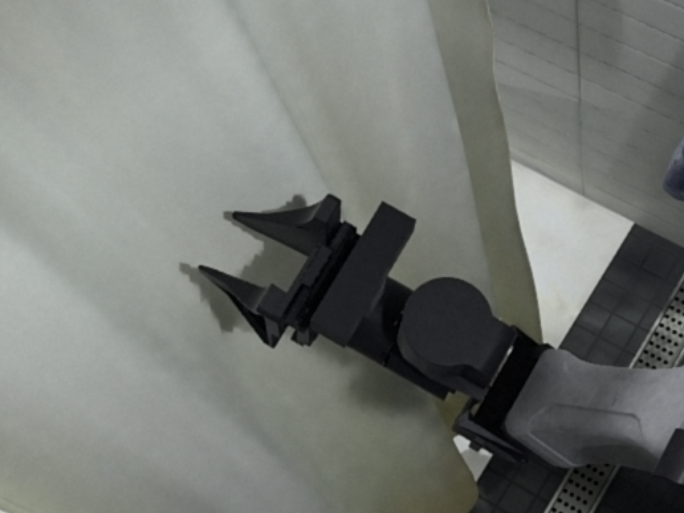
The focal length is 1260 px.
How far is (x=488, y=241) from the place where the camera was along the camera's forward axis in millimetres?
1719

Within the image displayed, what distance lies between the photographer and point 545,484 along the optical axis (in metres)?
2.14

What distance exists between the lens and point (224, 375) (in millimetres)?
1140

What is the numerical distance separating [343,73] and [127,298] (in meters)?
0.27

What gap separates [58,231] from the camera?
83.5cm

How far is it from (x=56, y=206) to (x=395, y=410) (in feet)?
2.34

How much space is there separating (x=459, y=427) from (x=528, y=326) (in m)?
1.17

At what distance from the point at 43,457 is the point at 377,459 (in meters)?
0.80

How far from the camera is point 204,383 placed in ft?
3.35

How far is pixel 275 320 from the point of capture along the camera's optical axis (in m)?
0.83

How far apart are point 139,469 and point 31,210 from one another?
253 millimetres

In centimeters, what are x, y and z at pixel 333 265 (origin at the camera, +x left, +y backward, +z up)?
(0.6, -84.1, -0.6)

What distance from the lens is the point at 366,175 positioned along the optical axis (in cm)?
122.4

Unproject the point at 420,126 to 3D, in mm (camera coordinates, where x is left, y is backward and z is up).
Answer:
(-72, -1148, 119)

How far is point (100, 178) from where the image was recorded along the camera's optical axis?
0.91m

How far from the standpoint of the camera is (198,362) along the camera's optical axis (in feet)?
3.45

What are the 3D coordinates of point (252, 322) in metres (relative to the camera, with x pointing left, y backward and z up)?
(0.065, -0.924, -0.049)
